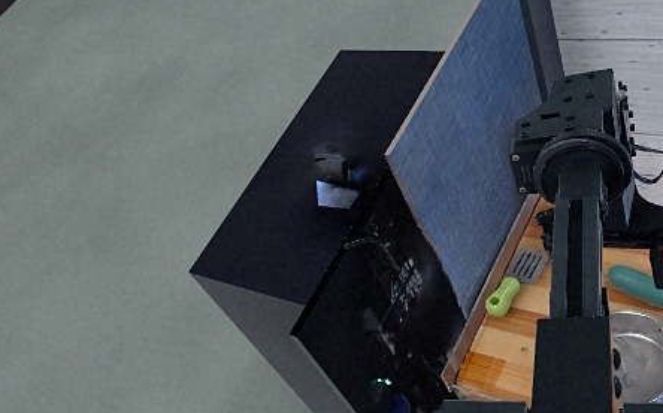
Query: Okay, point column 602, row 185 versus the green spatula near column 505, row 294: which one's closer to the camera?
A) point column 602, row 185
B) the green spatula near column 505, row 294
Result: A
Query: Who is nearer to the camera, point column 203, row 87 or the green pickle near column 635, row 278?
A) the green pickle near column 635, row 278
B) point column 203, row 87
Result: A
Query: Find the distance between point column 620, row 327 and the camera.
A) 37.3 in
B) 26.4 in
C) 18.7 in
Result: B
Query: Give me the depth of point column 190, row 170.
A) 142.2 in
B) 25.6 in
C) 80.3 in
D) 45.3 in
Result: C
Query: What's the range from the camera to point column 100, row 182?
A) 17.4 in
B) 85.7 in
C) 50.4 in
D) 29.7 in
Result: B
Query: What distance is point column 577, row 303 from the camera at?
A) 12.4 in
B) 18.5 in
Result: A
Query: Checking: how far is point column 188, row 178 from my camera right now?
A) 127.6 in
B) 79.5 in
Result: B
